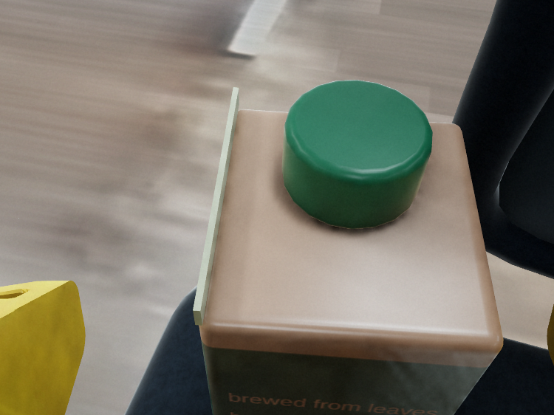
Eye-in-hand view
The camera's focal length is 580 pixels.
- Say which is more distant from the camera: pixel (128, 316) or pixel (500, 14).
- pixel (128, 316)
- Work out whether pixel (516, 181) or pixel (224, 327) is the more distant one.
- pixel (516, 181)
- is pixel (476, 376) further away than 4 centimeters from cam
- yes
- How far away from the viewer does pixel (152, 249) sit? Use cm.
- approximately 79.9 centimeters
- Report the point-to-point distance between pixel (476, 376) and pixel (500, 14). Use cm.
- approximately 12.1 centimeters
